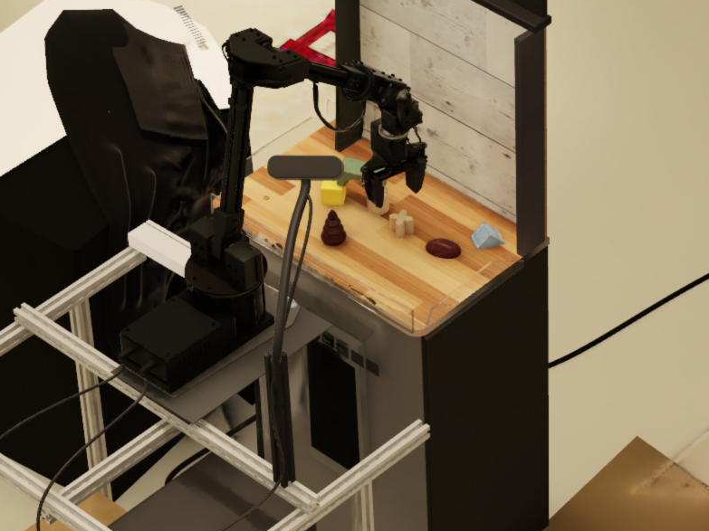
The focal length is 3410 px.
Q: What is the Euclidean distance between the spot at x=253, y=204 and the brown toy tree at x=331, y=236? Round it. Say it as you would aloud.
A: Fourteen centimetres
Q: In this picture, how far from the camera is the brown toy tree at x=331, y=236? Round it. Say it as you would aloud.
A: Four hundred fifty centimetres
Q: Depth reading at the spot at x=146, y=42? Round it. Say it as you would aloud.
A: Four hundred ninety-one centimetres
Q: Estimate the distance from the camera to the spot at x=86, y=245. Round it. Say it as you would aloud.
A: Four hundred sixty-two centimetres
